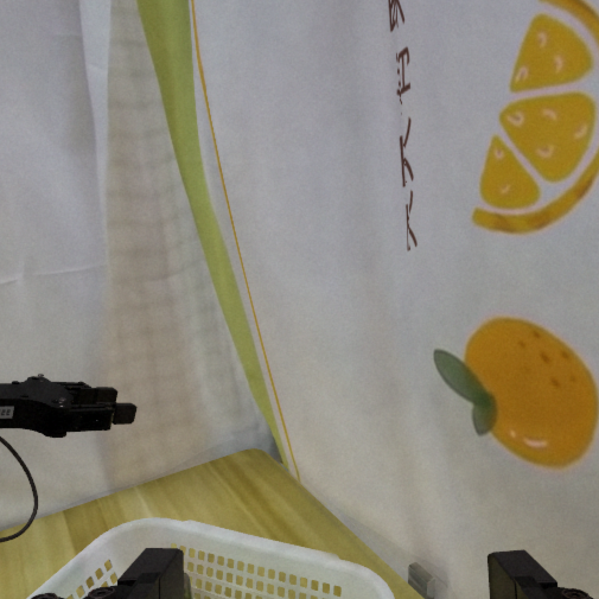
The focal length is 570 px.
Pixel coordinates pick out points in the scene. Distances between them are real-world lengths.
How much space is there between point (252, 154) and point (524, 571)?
523mm

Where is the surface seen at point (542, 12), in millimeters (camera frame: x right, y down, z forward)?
(124, -146, 281)

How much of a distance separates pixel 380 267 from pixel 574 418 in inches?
8.12

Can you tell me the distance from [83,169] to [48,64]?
0.361 ft

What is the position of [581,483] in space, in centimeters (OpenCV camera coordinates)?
(16.8, 10.9, 33.8)

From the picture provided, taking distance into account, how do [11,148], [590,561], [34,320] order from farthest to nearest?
[34,320]
[11,148]
[590,561]

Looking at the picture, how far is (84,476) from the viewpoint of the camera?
0.738 metres

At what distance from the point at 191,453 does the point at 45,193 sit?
40.4cm

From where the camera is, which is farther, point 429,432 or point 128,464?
point 128,464

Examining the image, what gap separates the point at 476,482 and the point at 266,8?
45.4 centimetres

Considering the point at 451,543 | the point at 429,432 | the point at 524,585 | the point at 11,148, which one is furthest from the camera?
the point at 11,148

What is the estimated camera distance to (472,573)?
1.712 ft

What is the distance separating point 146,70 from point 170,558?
0.611m

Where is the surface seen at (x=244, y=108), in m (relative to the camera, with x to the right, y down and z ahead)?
(-0.056, -0.197, 0.583)

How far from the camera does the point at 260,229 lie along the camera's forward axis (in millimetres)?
603

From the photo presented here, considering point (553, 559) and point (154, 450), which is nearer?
point (553, 559)

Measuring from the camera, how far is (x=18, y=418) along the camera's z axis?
48.6 cm

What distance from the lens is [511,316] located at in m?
0.354

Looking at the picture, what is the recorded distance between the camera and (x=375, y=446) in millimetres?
581

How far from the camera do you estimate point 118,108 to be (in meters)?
0.630

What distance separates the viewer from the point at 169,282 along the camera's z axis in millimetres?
747

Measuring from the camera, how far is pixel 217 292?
0.738 metres
